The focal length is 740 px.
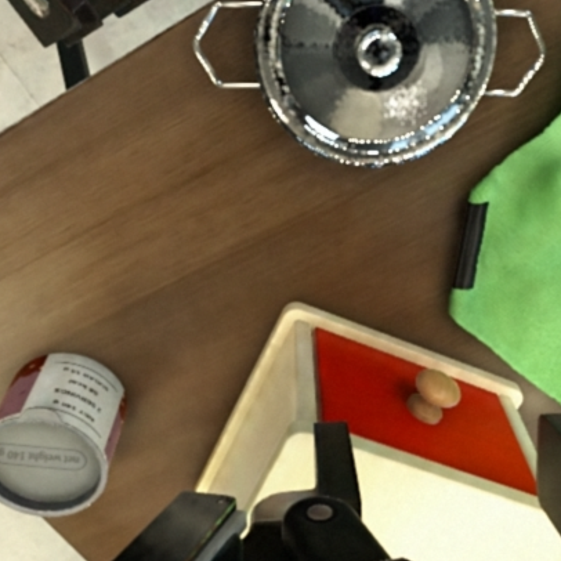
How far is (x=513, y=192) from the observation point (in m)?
0.36

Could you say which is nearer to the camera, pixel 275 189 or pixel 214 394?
pixel 275 189

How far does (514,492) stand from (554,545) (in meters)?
0.03

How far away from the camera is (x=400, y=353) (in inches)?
15.69

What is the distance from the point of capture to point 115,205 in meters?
0.37

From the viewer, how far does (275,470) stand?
0.31 m

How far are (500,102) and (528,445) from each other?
0.17 metres

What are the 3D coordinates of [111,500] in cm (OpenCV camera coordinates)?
(-10.4, 13.6, 46.2)

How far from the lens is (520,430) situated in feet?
1.26

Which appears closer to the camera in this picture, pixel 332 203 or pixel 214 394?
pixel 332 203

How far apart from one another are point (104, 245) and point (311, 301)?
111mm

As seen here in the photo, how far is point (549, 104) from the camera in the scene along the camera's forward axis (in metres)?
0.34

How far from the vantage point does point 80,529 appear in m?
0.47

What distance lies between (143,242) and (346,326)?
114mm

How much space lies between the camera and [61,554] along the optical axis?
1.48 meters

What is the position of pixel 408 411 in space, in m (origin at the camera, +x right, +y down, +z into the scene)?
(0.062, 0.063, 0.355)

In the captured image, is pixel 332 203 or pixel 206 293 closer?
pixel 332 203
